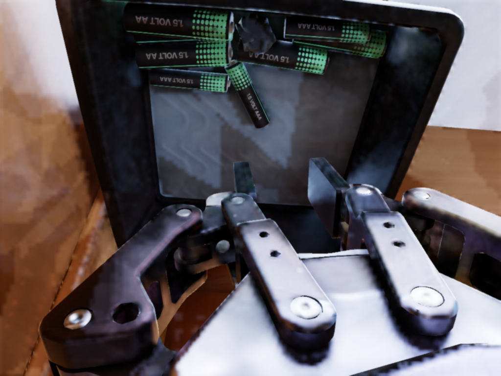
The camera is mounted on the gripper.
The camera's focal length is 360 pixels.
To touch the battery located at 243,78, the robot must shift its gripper 1.2 cm to the left, 3.9 cm up and 5.7 cm forward.
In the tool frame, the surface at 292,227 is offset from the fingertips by 2.6 cm to the right, 7.3 cm down and 7.3 cm forward.
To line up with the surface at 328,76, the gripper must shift right.
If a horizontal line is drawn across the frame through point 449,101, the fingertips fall below it.
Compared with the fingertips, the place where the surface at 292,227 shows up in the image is lower.
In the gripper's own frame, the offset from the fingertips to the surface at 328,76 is 3.9 cm to the right, 3.9 cm up and 6.1 cm forward.
